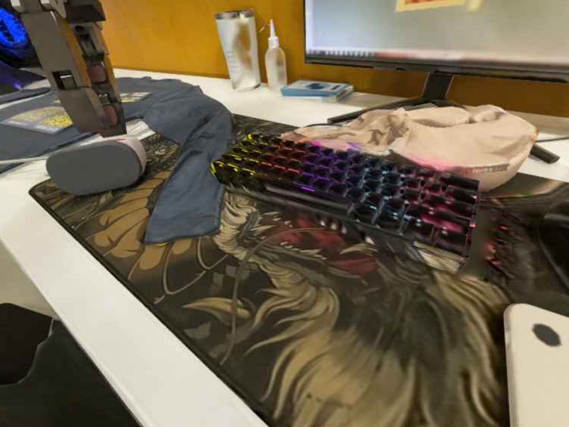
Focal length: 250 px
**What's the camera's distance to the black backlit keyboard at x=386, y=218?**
218 millimetres

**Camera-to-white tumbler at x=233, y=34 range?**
580 millimetres

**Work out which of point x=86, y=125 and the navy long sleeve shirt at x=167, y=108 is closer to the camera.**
point x=86, y=125

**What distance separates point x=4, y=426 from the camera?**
176 millimetres

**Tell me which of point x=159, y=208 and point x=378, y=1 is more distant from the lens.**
point x=378, y=1

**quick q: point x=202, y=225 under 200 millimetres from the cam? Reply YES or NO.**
NO

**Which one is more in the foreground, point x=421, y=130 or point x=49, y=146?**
point x=421, y=130

